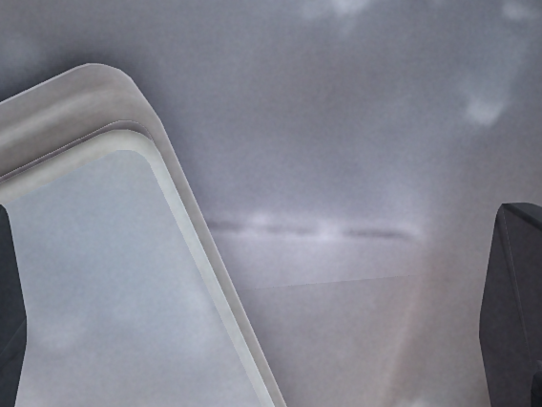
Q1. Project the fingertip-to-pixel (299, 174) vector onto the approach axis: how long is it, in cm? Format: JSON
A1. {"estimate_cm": 14.3}

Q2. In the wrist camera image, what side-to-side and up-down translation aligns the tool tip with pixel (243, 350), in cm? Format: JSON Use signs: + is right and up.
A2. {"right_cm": -0.4, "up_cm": -8.7}

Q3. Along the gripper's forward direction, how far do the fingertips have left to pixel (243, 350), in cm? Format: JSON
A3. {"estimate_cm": 9.0}

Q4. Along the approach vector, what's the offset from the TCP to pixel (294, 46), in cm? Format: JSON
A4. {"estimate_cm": 14.4}

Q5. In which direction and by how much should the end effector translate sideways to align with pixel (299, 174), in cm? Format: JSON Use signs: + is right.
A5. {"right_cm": 1.1}

